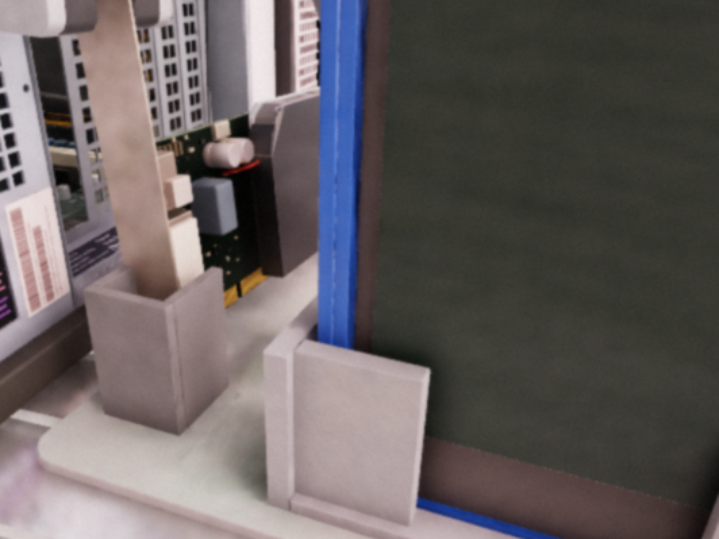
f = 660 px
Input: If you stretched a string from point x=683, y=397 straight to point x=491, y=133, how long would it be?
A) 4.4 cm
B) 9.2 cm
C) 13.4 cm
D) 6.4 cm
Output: D
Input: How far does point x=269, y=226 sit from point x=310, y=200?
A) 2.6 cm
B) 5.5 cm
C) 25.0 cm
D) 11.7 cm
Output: A
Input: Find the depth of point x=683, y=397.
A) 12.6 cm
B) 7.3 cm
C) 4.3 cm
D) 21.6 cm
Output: A
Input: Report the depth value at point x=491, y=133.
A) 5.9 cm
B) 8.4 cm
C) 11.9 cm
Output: C
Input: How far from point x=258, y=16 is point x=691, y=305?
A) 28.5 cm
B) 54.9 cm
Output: A
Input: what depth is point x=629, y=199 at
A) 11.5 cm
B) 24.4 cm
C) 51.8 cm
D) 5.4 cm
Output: A
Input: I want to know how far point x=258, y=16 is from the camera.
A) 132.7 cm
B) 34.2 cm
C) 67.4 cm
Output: B
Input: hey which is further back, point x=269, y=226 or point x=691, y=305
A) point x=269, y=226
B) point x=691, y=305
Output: A
